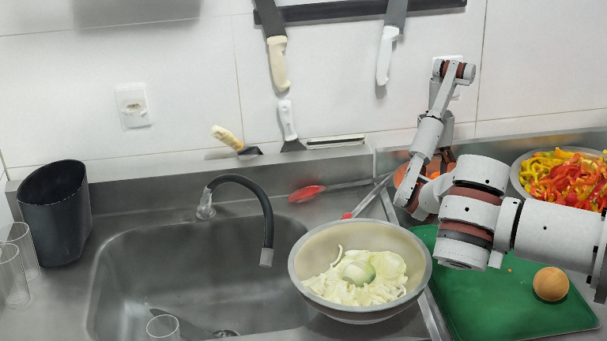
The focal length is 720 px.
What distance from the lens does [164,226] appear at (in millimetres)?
1874

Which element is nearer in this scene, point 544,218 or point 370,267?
point 544,218

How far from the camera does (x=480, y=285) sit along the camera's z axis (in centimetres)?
164.1

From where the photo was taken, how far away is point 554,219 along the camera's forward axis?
105.4 centimetres

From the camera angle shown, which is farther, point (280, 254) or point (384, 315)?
point (280, 254)

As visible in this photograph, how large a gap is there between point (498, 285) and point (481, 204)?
0.608 m

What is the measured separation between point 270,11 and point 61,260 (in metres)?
0.780

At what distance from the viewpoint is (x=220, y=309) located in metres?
1.922

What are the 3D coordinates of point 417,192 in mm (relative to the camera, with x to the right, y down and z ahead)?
(238, 45, 1505)

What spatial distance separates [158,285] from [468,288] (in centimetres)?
83.3

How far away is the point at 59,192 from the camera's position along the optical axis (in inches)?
71.95

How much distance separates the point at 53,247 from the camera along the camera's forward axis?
171.8cm

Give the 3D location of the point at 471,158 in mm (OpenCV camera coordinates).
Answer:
(262, -19, 1124)

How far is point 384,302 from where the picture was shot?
1.492 m

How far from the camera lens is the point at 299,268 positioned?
1.611 metres

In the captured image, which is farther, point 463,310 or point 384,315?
point 463,310

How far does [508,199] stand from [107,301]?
3.374 ft
